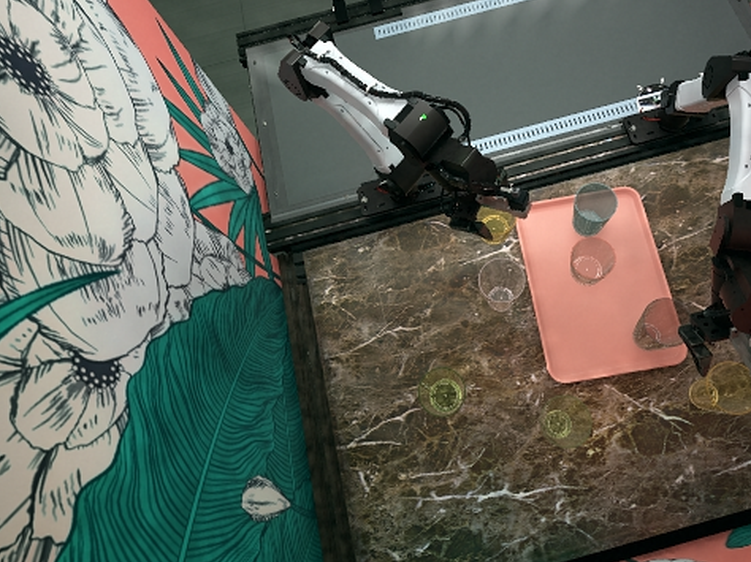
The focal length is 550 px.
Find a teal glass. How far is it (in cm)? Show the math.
Position in the image: (591, 209)
Opposite edges: (573, 226), (611, 188)
Span in pixels = sqrt((611 - 573)**2 + (226 - 188)**2) = 54 px
Actual span ~ 10.7 cm
Distance from the camera = focal length * actual span / span in pixels = 550 * 10.7 / 54 = 109.0 cm
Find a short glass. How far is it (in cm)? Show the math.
Position in the image: (590, 250)
Opposite edges: (593, 236), (593, 284)
Span in pixels = 284 - 236 = 48 px
Actual span ~ 9.3 cm
Distance from the camera = focal length * actual span / span in pixels = 550 * 9.3 / 48 = 106.6 cm
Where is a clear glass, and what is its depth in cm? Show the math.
Position in the image: (504, 274)
Opposite edges: (491, 259), (513, 303)
Span in pixels = sqrt((513 - 491)**2 + (303 - 259)**2) = 49 px
Actual span ~ 9.1 cm
Distance from the camera = focal length * actual span / span in pixels = 550 * 9.1 / 49 = 102.1 cm
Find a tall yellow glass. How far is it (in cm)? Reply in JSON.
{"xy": [732, 379], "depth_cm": 96.0}
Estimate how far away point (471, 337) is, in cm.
110.0
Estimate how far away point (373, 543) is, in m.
0.98
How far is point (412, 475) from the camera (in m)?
1.02
